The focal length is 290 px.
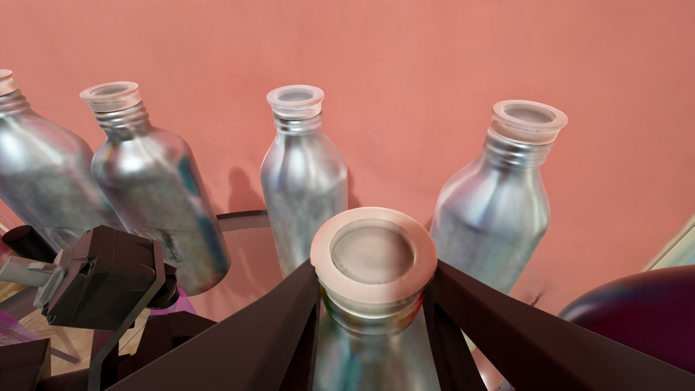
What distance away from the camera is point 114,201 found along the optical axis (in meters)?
0.230

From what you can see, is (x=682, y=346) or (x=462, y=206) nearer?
(x=682, y=346)

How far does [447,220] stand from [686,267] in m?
0.108

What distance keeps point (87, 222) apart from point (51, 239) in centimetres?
3.0

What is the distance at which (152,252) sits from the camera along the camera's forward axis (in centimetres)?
11.2

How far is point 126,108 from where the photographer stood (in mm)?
212

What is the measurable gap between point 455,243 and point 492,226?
0.026 metres

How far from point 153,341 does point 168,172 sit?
132 millimetres

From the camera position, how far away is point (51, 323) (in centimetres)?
8.9

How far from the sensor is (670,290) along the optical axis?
7.2 cm

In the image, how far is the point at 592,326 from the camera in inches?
3.17

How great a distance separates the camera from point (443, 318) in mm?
81

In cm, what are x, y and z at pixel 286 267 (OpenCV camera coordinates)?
(-5.3, 6.3, 25.5)

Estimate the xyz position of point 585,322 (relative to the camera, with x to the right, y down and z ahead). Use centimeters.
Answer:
(6.8, 3.6, 8.4)

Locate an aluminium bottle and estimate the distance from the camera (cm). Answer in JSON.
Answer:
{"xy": [145, 195], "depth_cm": 22.8}

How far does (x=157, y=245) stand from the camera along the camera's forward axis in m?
0.117

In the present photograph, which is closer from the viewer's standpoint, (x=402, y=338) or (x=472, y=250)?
(x=402, y=338)
